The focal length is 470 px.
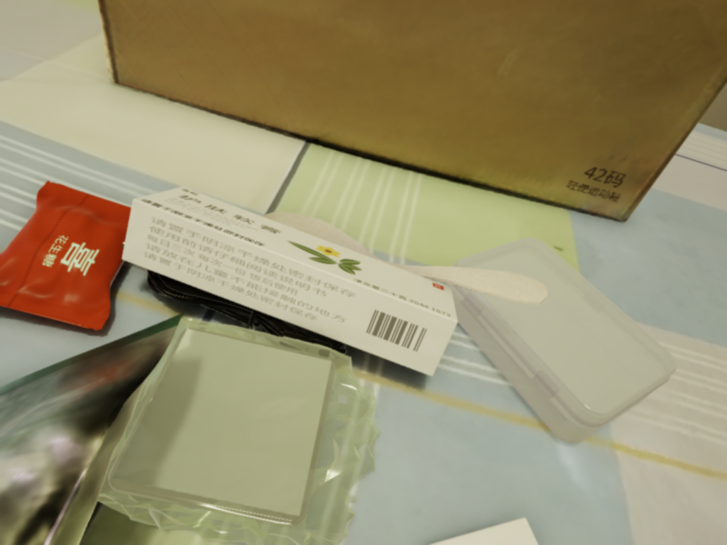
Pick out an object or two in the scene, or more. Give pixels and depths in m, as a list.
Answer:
- red snack packet (76, 257): 0.177 m
- white ointment box (309, 298): 0.171 m

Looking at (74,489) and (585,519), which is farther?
(585,519)

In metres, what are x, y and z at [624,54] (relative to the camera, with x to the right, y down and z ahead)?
(0.131, -0.110, 0.234)

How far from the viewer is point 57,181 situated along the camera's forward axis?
0.739 ft

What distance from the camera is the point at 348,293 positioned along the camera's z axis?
0.169 metres

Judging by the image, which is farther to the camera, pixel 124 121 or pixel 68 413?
pixel 124 121

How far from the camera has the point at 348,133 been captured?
0.288 m

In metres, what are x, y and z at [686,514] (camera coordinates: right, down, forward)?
(0.121, 0.091, 0.174)

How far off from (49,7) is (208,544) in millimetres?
388

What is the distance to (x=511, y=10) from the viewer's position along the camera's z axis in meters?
0.227

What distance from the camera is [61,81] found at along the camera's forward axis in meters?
0.281

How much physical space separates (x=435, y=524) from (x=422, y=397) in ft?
0.154

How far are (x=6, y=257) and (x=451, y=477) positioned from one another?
18.1 centimetres

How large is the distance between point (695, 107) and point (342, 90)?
19.0 centimetres

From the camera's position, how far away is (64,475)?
0.290 ft

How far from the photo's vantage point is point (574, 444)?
186 millimetres

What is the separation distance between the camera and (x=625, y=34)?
228 mm

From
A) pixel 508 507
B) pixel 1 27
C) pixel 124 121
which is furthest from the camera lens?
pixel 1 27
